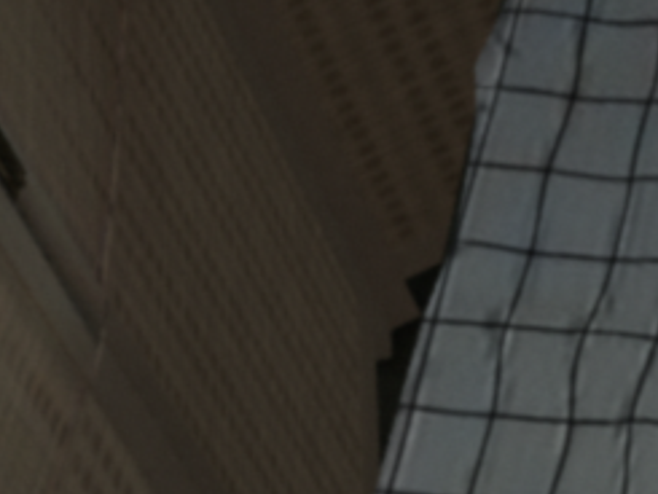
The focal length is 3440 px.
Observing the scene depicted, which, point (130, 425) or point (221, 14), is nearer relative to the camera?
point (130, 425)

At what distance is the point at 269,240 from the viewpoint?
90.96 inches

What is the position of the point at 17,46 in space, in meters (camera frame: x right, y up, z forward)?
(-0.167, 0.107, 1.842)

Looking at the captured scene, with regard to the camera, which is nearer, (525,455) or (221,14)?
(525,455)

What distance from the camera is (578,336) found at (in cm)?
165.2

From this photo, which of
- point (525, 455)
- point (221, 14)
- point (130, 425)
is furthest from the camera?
point (221, 14)

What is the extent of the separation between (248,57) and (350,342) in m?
0.26

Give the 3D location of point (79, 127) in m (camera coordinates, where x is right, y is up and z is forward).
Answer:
(-0.140, 0.067, 1.924)

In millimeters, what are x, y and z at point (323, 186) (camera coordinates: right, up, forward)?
(-4, 44, 2475)

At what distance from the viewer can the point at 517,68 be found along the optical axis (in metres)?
1.77

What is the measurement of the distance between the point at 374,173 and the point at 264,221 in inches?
7.97

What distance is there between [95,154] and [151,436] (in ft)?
0.53

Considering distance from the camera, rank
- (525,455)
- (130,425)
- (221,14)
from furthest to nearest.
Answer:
(221,14)
(130,425)
(525,455)

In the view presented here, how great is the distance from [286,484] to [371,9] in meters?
0.36

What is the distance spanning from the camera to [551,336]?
5.436 feet

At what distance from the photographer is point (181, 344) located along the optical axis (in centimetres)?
204.0

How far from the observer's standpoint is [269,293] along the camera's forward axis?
2280 mm

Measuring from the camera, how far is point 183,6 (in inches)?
87.03

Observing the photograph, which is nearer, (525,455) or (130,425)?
(525,455)

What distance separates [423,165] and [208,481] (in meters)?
0.54

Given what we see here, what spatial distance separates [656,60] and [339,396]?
0.72m

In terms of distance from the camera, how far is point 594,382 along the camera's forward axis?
163.3 centimetres

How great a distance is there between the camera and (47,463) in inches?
71.39
